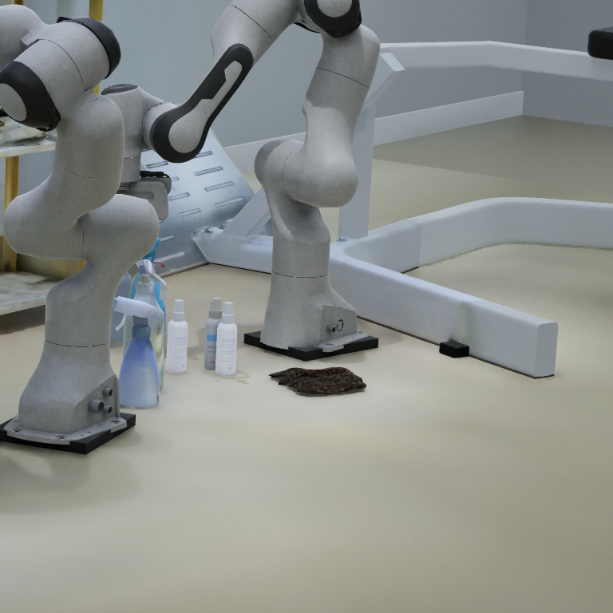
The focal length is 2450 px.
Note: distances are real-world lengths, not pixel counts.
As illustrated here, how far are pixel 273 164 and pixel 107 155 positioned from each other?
0.872m

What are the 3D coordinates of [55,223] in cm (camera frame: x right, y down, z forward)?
(-40.8, -13.4, 397.3)

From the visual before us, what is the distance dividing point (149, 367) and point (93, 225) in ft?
1.209

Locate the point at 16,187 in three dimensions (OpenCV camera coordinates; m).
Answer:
(-0.594, -0.244, 5.008)

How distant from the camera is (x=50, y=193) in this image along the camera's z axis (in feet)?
12.979

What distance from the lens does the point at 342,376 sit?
448.2cm

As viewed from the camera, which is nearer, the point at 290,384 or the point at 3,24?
the point at 3,24

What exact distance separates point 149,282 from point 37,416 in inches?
17.76

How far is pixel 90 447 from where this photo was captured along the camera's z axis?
157.31 inches

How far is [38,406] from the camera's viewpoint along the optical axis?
4010mm

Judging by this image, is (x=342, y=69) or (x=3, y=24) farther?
(x=342, y=69)

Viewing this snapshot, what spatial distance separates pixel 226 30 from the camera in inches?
181.30

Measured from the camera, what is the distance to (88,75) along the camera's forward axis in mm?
3813

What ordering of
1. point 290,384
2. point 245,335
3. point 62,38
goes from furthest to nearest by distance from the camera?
1. point 245,335
2. point 290,384
3. point 62,38

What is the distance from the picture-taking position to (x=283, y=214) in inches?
184.67

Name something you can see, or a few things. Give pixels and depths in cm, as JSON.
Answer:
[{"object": "blue spray bottle", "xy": [138, 350], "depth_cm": 427.6}, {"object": "small white spray bottle", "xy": [228, 330], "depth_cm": 451.9}]

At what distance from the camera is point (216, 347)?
454.0cm

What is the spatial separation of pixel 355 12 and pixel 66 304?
3.032 ft
